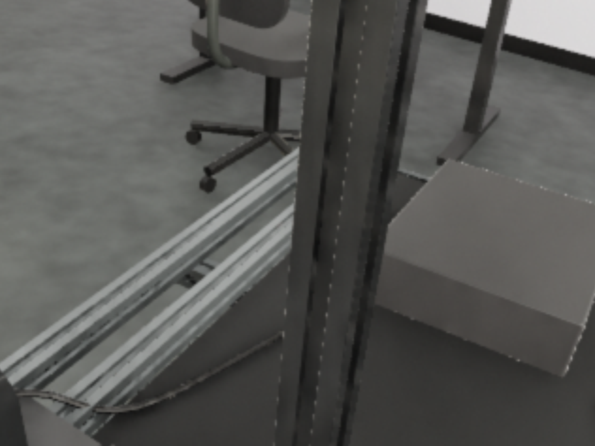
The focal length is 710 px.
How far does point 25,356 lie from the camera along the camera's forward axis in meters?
0.65

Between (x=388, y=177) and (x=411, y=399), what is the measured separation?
43.4 centimetres

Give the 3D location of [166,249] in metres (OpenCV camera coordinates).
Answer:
(-0.145, 0.031, 0.800)

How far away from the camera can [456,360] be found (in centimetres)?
71.4

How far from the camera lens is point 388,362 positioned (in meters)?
0.70

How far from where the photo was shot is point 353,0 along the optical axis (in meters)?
0.24

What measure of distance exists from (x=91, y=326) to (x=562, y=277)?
47.7 cm

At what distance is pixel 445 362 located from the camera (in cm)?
71.0

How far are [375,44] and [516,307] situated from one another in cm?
51.7

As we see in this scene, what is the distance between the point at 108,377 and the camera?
0.63 m

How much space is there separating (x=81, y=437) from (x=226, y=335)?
0.20 m

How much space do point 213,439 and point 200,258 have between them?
269 millimetres

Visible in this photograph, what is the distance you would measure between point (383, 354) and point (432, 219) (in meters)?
0.18

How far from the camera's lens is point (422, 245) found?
0.76 meters

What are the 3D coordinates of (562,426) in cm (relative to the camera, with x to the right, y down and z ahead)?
(24.8, 19.0, 64.7)

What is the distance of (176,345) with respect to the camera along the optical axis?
69.7 centimetres

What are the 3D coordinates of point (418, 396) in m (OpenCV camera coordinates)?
(0.116, 0.166, 0.667)

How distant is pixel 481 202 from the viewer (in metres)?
0.85
